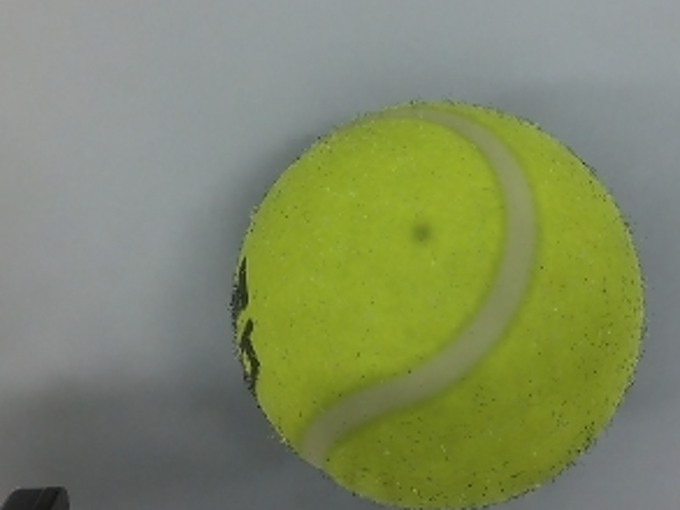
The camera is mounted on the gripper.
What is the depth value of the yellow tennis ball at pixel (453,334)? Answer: 15.2 cm
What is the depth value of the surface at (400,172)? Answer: 15.9 cm
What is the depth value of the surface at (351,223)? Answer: 15.8 cm
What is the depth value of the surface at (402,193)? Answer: 15.7 cm
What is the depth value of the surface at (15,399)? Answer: 22.6 cm
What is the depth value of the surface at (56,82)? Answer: 20.9 cm
